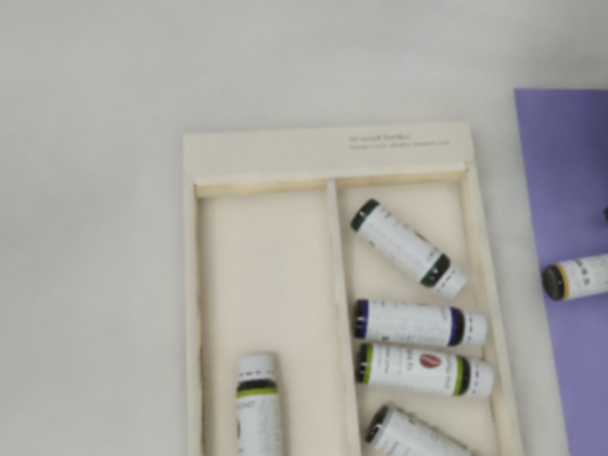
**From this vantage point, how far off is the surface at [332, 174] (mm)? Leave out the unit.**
423

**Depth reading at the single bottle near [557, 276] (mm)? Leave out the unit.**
409

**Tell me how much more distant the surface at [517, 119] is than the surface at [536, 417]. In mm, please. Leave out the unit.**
64

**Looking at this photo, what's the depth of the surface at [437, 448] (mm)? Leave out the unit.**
374

